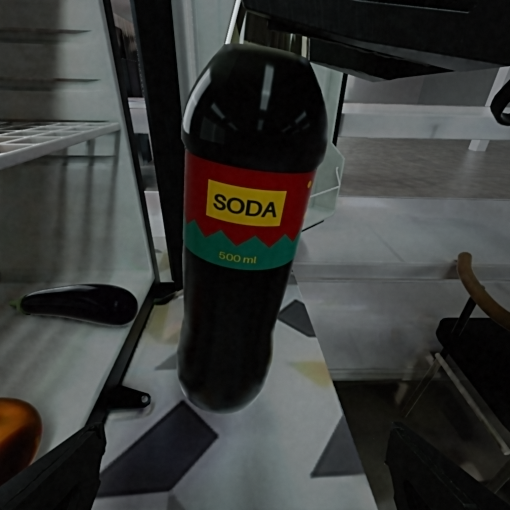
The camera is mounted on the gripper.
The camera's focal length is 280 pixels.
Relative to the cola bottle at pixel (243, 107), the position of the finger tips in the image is lower.
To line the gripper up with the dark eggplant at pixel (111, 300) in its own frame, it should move 16.0cm left and 6.9cm down.
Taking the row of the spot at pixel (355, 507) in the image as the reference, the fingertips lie above it.
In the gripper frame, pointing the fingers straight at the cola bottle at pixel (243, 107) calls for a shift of 0.1cm left and 10.0cm up.
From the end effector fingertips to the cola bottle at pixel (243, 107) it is 10.9cm.
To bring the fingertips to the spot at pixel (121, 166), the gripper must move 16.2cm left, 7.4cm up and 30.0cm forward.
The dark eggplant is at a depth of 32.1cm.
